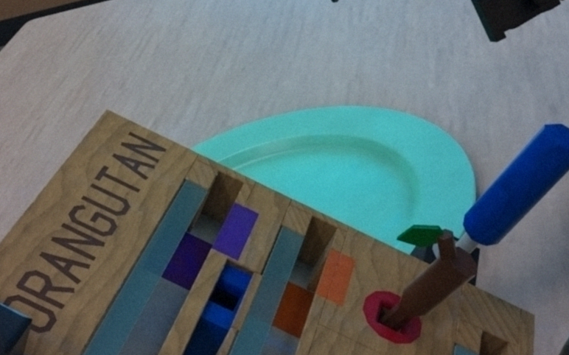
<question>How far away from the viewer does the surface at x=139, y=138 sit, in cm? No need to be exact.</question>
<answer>31cm.</answer>
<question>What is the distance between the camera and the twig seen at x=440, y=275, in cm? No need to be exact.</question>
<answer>27cm.</answer>
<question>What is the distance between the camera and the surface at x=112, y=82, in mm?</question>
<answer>807mm.</answer>
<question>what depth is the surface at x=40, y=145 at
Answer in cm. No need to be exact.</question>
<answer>73cm.</answer>
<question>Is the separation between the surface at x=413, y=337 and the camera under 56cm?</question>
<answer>Yep.</answer>
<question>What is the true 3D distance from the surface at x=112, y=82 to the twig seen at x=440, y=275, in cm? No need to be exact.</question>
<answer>60cm.</answer>
